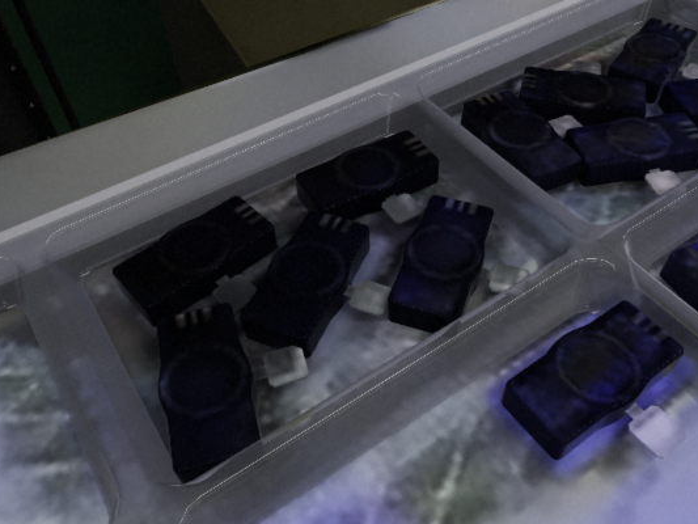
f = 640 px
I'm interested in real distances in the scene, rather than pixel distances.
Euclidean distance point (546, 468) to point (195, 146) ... 139mm
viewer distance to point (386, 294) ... 133mm
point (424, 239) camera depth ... 138mm
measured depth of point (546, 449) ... 113mm
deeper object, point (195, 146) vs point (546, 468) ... point (195, 146)
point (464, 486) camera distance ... 111mm
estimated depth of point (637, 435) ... 111mm
